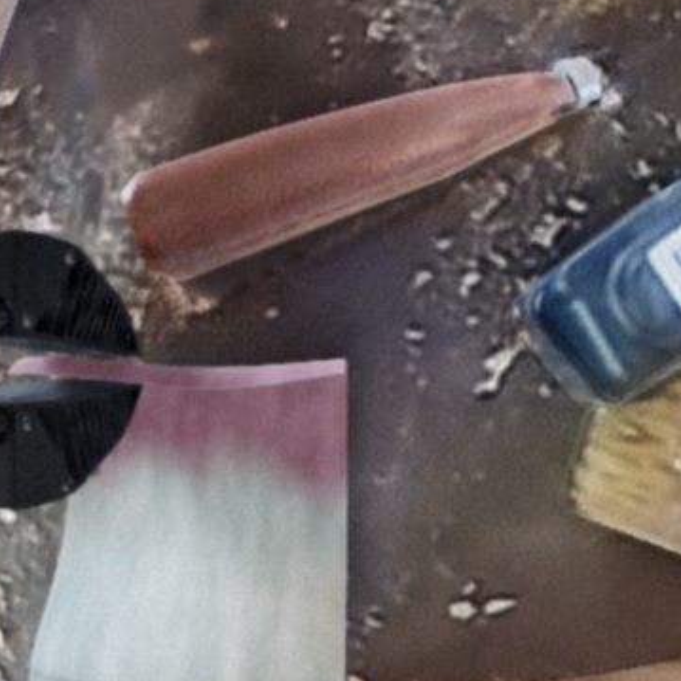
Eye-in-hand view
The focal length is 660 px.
[request] how far is it the red brown wooden tool handle at pixel (198, 222) to the sandpaper sheet at pixel (200, 594)
[reply] 10.7 cm
[request] Depth reading at the red brown wooden tool handle at pixel (198, 222)?
[reply] 17.5 cm
[request] camera to the sandpaper sheet at pixel (200, 594) distance pls
[reply] 18.2 cm
[request] Is the camera more than 37 cm away from the spot at (160, 441)?
[reply] no
[request] Along the viewing direction, how far away is the spot at (215, 423)?
[reply] 19.6 cm
